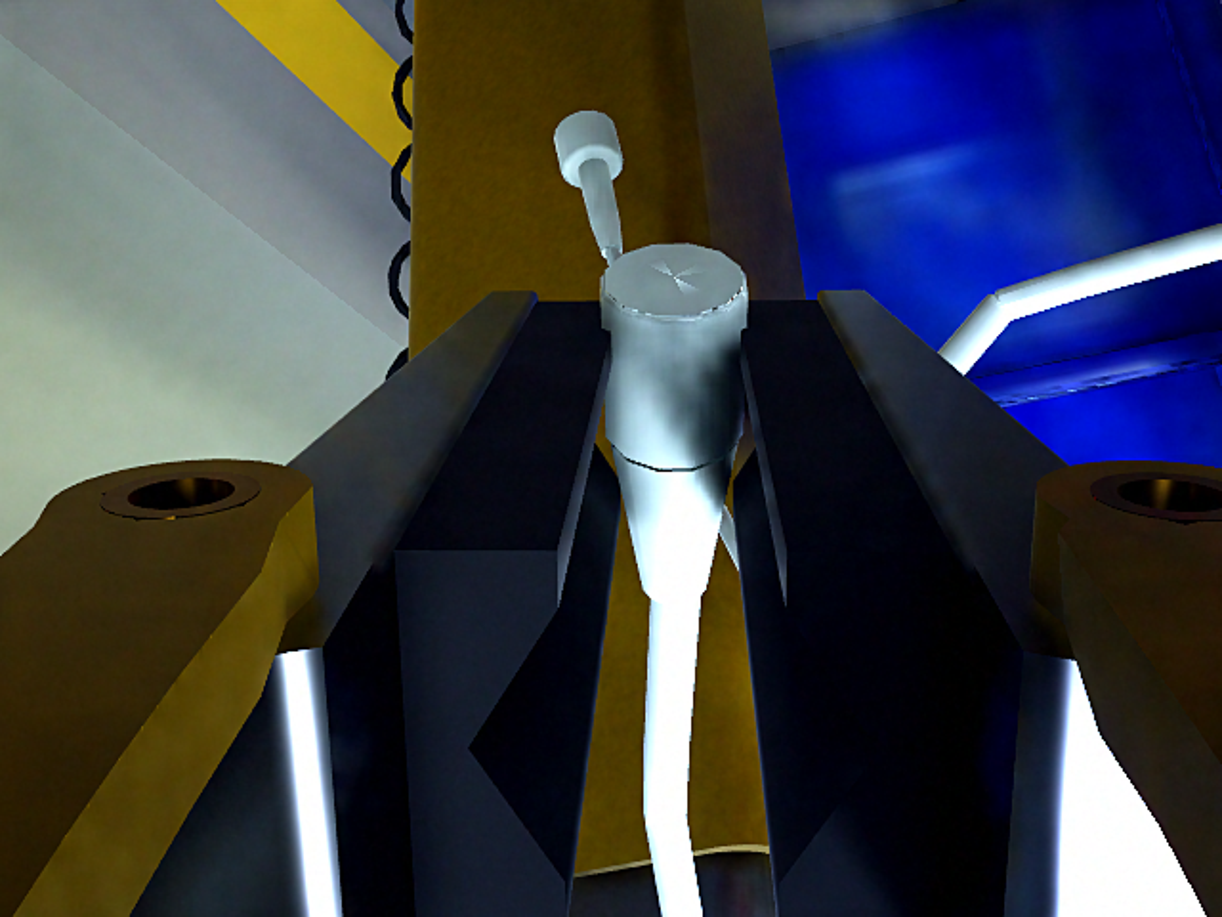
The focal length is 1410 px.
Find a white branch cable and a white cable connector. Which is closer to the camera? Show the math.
White branch cable: at (1104, 274), depth ≈ 19.0 cm
White cable connector: at (667, 428), depth ≈ 11.7 cm
Compare the depths: 11.7 < 19.0
Closer to the camera: white cable connector
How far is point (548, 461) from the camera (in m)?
0.079
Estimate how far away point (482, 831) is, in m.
0.069
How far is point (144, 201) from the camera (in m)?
1.324
